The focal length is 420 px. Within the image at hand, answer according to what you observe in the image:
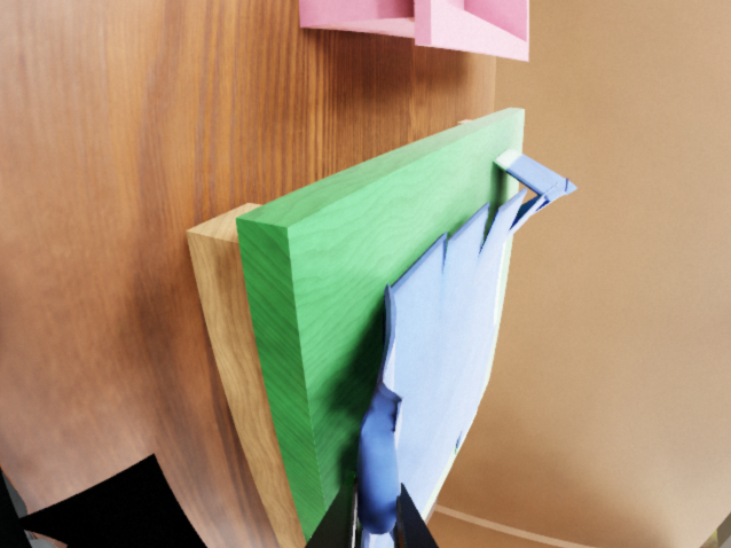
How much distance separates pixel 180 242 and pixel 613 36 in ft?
2.252

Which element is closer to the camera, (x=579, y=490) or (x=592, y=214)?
(x=592, y=214)

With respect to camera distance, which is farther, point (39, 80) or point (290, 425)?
point (290, 425)

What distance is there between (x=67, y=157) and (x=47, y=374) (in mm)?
76

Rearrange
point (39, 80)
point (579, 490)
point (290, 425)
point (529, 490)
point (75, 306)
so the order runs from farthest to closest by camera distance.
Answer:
point (529, 490)
point (579, 490)
point (290, 425)
point (75, 306)
point (39, 80)

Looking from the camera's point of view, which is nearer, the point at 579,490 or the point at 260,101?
the point at 260,101

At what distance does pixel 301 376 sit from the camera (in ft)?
0.435

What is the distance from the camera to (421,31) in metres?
0.156

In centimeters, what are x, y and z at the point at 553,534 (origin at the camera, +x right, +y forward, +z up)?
(51.5, 91.5, -72.2)

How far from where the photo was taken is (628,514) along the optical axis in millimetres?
783

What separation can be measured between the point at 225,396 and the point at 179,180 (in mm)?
116

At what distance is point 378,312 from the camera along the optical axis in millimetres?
176

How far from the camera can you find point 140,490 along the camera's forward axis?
0.049 feet

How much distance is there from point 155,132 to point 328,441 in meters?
0.139

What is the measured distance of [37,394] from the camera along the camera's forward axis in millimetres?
112

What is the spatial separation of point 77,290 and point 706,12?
2.671 ft

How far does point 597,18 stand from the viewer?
50.7 centimetres

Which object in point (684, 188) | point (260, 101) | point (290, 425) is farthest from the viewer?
point (684, 188)

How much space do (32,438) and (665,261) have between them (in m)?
0.802

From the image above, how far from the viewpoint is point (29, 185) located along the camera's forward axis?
0.100m

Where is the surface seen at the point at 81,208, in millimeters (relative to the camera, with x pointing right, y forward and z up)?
(-98, 120, 22)

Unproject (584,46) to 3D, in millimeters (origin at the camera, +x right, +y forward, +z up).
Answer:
(353, 536, 362)

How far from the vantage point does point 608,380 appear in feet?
2.339
